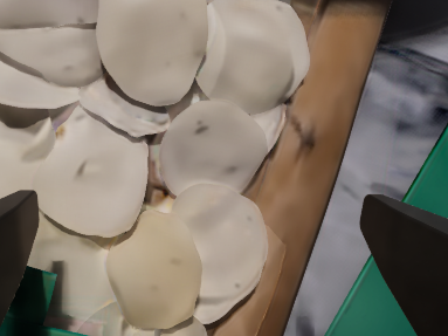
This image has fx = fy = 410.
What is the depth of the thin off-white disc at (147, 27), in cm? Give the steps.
Real size: about 4.0 cm
Edges: (97, 25), (208, 30)
Size in pixels = sqrt((208 - 97)^2 + (30 - 25)^2) = 111 px
Depth = focal length * real size / size in pixels = 410 * 4.0 / 111 = 14.8 cm
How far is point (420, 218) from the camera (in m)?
0.091
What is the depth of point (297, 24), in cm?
16.8
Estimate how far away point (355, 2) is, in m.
0.176
